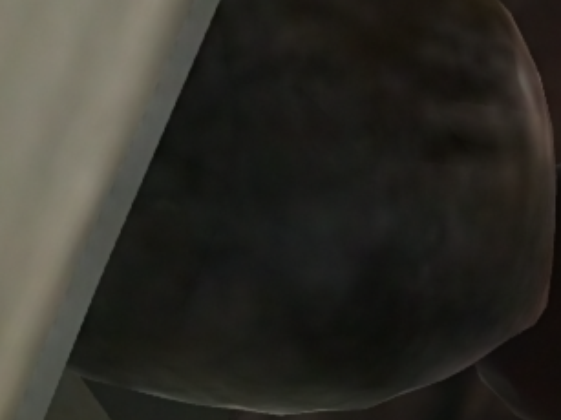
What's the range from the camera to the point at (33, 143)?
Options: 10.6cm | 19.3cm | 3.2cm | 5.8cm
19.3cm

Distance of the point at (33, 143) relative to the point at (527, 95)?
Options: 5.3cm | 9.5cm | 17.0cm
17.0cm

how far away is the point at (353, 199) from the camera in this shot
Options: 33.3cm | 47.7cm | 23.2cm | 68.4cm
33.3cm

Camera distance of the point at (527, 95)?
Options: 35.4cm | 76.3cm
35.4cm

